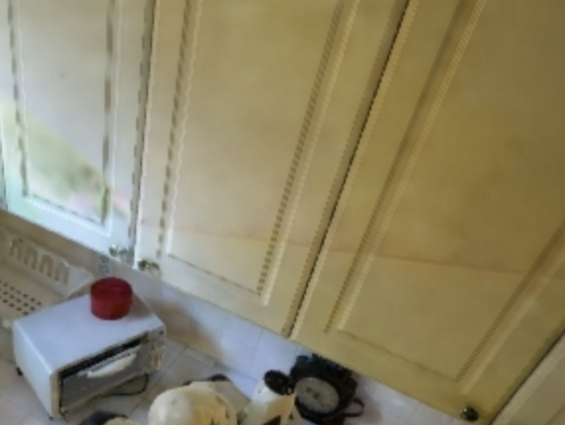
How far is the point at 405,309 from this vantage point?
959 millimetres

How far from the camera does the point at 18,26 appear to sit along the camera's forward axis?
1.00 meters

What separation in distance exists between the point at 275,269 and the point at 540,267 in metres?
0.42

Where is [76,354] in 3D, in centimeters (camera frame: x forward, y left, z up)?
(124.2, 52.2, -35.8)

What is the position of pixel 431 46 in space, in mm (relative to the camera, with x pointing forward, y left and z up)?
(790, -185, 212)

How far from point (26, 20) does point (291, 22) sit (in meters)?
0.52

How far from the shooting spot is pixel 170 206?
105.2cm

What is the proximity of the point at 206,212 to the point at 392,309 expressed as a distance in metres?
0.38

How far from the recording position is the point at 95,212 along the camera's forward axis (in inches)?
44.37

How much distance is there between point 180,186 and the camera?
3.343ft

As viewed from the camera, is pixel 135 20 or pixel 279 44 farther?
pixel 135 20

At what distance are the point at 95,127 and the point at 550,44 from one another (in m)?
0.74

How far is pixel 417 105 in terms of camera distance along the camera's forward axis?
0.82 meters

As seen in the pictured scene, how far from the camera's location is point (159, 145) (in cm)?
99.8

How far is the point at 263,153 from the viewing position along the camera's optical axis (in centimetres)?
93.2

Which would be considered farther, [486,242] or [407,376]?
[407,376]

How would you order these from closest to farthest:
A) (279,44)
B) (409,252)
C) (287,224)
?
1. (279,44)
2. (409,252)
3. (287,224)
